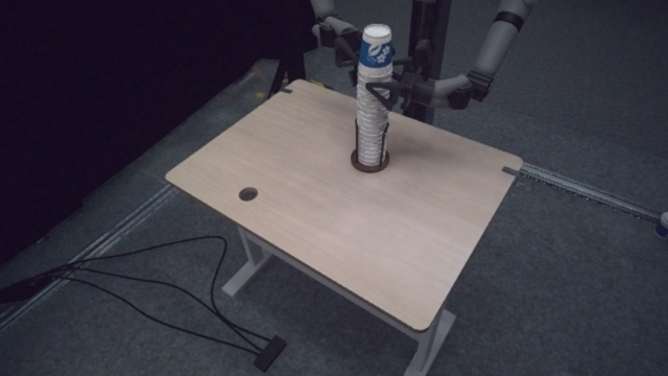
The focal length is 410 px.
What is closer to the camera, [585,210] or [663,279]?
[663,279]

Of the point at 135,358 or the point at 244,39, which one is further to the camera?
the point at 244,39

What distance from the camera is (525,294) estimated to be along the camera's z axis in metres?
1.530

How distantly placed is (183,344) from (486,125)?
70.88 inches

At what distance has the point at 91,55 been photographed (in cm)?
174.6

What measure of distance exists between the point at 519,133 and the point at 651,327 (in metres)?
1.086

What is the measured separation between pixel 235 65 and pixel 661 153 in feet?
7.733

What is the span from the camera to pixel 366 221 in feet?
3.258

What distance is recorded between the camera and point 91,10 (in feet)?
5.570

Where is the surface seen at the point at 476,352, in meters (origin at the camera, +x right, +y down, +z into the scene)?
(0.479, 0.553, 1.388)

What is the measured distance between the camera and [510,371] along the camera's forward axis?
134.0 cm

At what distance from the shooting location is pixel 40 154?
5.475 feet

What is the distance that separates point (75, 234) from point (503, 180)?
1.771 metres

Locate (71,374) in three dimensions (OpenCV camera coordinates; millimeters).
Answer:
(-889, 631, 1397)

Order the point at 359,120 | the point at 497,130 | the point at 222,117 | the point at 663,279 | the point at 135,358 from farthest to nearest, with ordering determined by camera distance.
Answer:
the point at 222,117, the point at 497,130, the point at 663,279, the point at 135,358, the point at 359,120

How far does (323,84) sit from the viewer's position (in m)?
2.601

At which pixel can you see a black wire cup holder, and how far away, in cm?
(381, 164), 110.3 cm

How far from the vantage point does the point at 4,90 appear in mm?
1510
